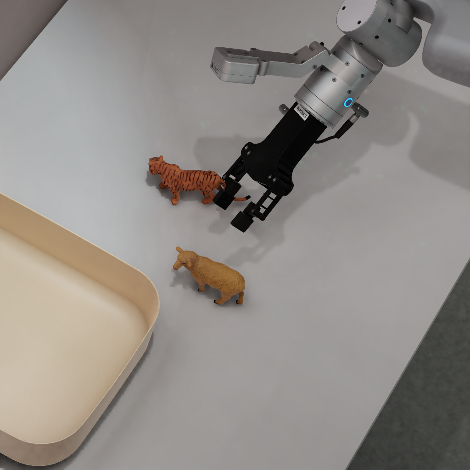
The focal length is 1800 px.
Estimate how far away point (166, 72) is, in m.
2.228
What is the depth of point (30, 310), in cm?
202.2
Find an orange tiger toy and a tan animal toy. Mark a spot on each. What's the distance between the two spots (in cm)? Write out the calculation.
Orange tiger toy: pixel (172, 172), depth ≈ 208.6 cm
Tan animal toy: pixel (216, 273), depth ≈ 202.1 cm
Difference in the image plane ≈ 12.7 cm
Depth difference = 208.6 - 202.1 = 6.5 cm
Distance = sqrt(difference in the image plane^2 + depth difference^2) = sqrt(12.7^2 + 6.5^2) = 14.3 cm
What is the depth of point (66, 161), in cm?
213.9
